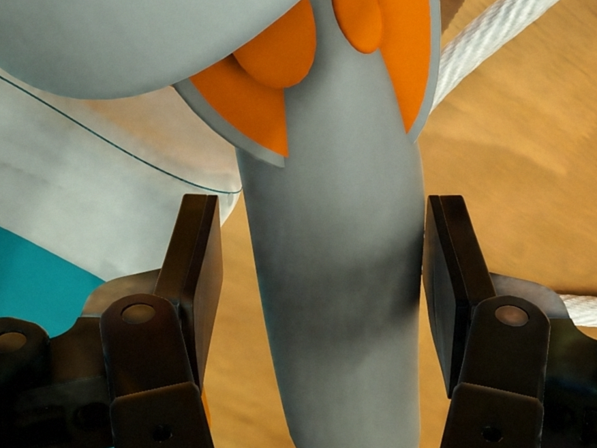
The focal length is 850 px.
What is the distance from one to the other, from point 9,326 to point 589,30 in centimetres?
33.4

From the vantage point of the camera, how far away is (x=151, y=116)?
30.8cm

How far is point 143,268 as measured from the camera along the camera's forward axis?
0.28 metres

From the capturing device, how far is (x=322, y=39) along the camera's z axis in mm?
133

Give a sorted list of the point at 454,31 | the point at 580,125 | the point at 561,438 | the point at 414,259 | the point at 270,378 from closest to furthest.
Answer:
1. the point at 561,438
2. the point at 414,259
3. the point at 454,31
4. the point at 580,125
5. the point at 270,378

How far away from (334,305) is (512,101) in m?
0.27

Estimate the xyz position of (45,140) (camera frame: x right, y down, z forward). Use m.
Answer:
(-0.077, -0.025, 0.259)

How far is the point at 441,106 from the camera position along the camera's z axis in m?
0.39

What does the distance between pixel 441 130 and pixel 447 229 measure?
247 millimetres

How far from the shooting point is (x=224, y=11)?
8.3cm

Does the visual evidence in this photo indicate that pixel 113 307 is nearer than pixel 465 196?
Yes

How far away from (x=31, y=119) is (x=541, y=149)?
0.837 feet

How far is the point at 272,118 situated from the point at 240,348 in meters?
0.30

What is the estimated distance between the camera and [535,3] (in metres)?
0.32

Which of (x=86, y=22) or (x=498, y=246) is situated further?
(x=498, y=246)

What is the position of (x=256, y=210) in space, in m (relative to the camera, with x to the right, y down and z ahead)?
(-0.008, -0.003, 0.158)

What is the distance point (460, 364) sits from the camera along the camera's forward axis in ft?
0.48

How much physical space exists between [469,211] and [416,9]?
0.29 meters

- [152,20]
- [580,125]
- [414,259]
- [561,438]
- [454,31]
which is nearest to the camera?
[152,20]

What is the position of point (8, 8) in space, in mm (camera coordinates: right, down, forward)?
(-30, -22, 87)

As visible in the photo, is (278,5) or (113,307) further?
(113,307)

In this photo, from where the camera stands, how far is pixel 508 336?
0.13 metres

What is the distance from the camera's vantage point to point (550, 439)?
13.4 centimetres
